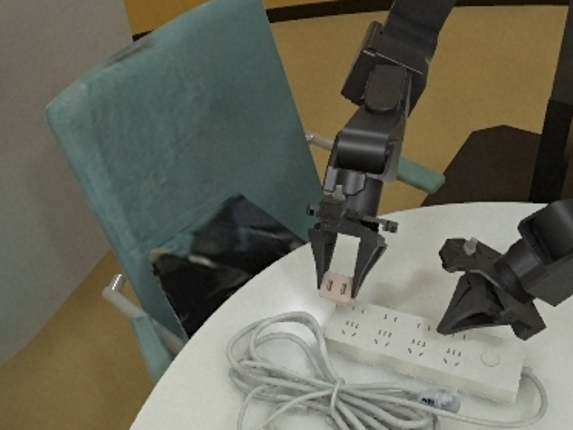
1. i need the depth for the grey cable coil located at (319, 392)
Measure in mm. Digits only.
829
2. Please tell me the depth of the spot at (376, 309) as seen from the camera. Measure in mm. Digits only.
925
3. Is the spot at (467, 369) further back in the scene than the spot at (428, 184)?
no
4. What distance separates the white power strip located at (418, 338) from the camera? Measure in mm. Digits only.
889
